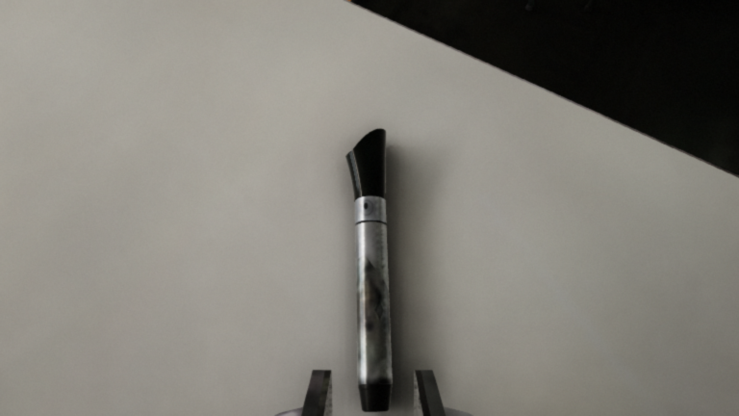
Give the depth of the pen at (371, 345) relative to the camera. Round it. 21 centimetres from the camera.
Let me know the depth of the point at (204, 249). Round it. The point at (204, 249) sits about 24 centimetres away.
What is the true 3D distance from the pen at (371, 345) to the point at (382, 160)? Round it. 9 centimetres or so.
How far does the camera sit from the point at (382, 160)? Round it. Somewhere near 24 centimetres.
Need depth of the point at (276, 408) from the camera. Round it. Looks like 21 centimetres.
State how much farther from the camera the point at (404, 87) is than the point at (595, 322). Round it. 5 centimetres.
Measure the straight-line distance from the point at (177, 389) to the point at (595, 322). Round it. Straight line: 20 centimetres.
